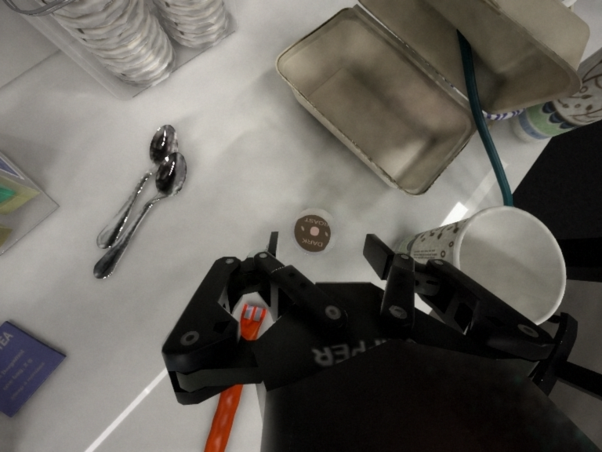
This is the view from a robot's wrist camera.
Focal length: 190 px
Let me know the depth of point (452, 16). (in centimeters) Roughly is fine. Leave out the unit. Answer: 19
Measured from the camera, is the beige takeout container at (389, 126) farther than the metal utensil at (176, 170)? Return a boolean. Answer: True
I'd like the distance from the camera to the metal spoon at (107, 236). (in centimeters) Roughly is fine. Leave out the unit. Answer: 22
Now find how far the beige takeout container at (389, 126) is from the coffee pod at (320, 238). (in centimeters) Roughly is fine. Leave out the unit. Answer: 21
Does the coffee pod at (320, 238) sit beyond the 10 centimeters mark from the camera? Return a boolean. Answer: True
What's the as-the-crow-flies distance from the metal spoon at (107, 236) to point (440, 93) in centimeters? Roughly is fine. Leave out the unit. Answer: 45
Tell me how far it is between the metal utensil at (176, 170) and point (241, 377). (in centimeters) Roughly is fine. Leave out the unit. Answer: 25
